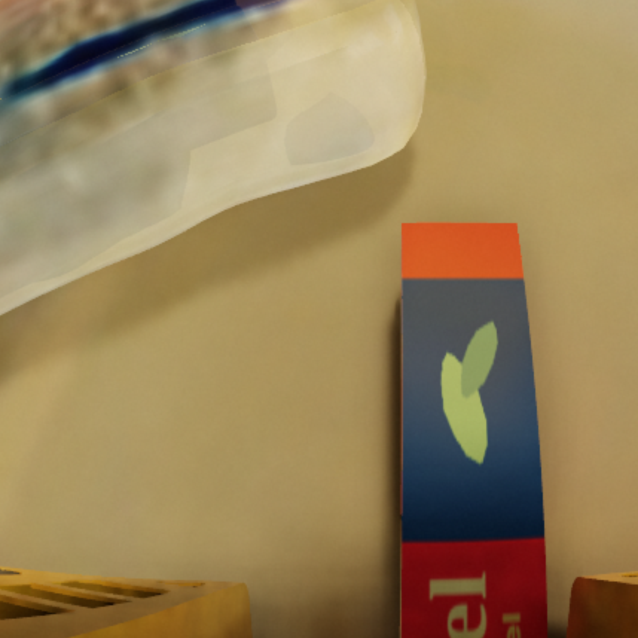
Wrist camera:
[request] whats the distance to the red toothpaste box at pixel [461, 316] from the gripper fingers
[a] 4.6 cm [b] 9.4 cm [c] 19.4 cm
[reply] [a]
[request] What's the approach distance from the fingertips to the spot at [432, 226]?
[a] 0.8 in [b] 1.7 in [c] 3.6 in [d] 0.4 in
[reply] [a]
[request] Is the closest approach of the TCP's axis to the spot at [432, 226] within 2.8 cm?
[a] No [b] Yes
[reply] [a]
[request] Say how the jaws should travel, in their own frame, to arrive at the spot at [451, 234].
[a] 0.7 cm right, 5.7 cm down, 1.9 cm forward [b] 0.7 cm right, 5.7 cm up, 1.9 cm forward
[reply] [b]
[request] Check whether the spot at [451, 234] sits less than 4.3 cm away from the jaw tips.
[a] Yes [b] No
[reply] [b]
